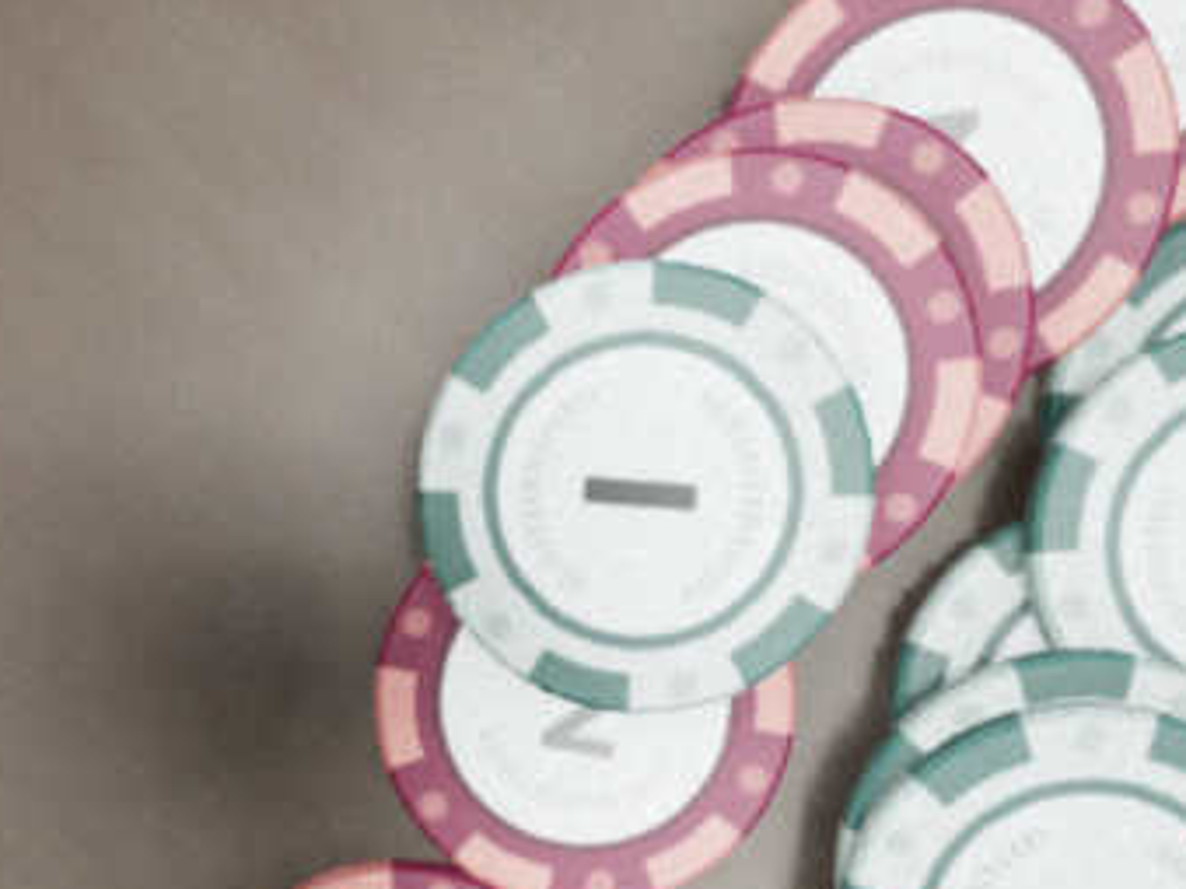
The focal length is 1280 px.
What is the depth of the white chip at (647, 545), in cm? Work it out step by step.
Actual span ~ 3.9 cm
Edge pixels: (647, 259), (647, 714)
Span in the image = 714 - 259 = 455 px
Depth = focal length * actual span / span in the image = 1280 * 3.9 / 455 = 11.0 cm
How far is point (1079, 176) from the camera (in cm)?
11.2
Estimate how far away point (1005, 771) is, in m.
0.107
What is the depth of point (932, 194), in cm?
11.2
